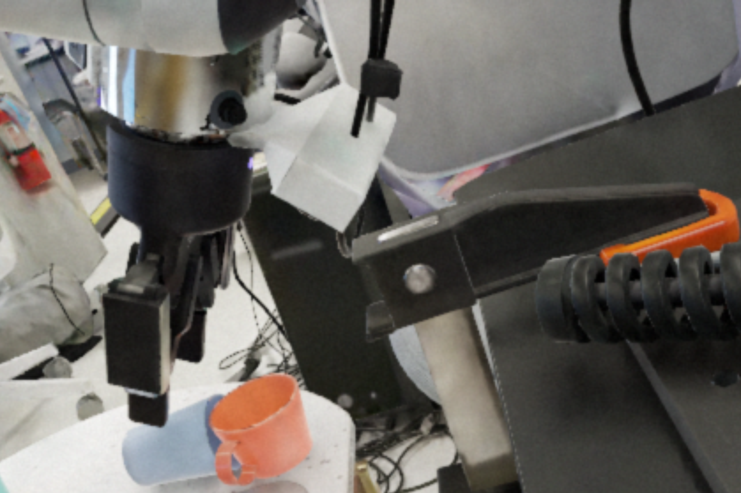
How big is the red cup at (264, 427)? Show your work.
Actual span: about 5.2 cm
Endpoints: (219, 439), (305, 417)
Span in the image = sqrt((305 - 219)^2 + (439 - 417)^2) = 89 px
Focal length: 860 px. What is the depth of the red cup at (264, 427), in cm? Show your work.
Distance = focal length * actual span / span in the image = 860 * 5.2 / 89 = 50.2 cm
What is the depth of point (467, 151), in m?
1.032
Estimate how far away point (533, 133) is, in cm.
102.9
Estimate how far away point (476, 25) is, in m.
0.987
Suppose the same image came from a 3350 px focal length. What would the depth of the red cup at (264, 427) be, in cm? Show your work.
Distance = focal length * actual span / span in the image = 3350 * 5.2 / 89 = 195.7 cm
